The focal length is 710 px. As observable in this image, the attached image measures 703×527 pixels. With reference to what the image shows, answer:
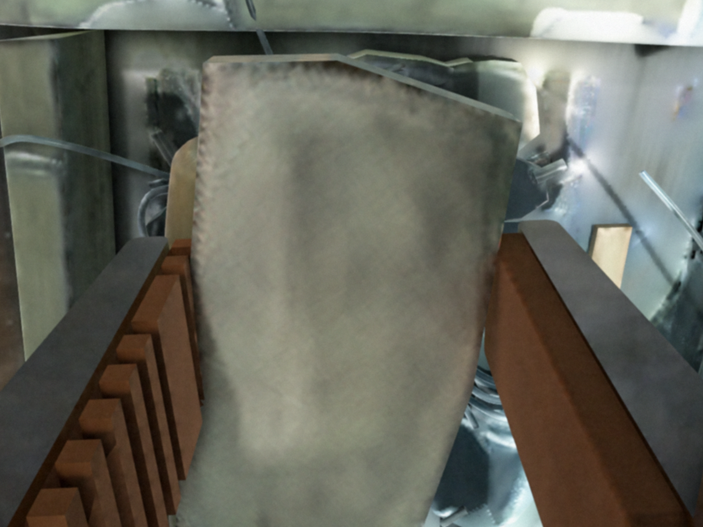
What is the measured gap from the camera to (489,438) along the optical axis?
159 mm

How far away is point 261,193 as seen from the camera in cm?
6.3

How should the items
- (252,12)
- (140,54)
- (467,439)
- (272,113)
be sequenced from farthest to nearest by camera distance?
(467,439) → (140,54) → (252,12) → (272,113)

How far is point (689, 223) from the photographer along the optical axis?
12.0cm

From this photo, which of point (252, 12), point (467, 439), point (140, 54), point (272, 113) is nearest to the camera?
point (272, 113)

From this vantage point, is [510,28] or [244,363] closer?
[244,363]

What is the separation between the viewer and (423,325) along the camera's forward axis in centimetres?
6.8

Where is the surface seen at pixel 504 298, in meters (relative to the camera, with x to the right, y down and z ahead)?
(0.014, 0.003, 0.064)

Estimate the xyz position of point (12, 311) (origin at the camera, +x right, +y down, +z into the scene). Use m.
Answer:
(-0.078, 0.011, 0.163)

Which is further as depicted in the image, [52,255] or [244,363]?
[52,255]

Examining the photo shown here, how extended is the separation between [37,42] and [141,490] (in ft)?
0.273

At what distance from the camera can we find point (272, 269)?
65mm

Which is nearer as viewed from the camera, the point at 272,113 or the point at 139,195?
the point at 272,113

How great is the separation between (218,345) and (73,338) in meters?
0.017

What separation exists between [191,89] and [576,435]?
112mm

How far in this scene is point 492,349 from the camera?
71mm

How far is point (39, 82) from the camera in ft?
0.364

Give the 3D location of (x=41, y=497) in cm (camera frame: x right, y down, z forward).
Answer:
(-1.7, 1.3, 3.8)

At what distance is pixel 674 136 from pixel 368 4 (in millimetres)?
71

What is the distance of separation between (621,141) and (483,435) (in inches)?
2.75

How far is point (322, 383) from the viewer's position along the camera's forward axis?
7.0 cm

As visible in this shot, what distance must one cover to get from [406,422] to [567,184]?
88 mm

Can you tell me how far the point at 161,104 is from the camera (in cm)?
13.8
